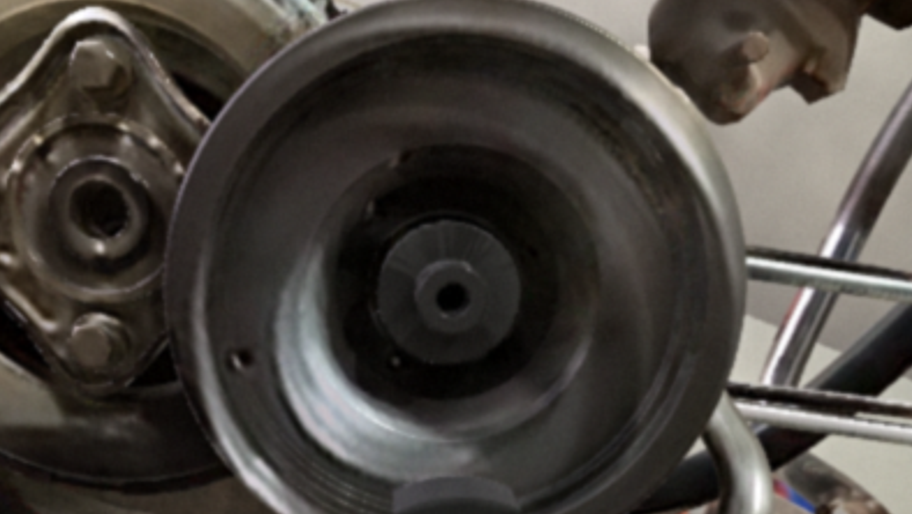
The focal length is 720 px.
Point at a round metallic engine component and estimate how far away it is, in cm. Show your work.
Location: (420, 105)
Opposite edges: (164, 277), (747, 270)
Span in pixels = √((747 − 164)² + (277 − 270)²) = 583 px
Real span ≈ 10.4 cm
Depth = focal length × real span ÷ span in pixels = 720 × 10.4 ÷ 583 = 12.8 cm
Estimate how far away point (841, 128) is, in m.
1.54
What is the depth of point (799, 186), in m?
1.56
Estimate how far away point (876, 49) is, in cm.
151.1
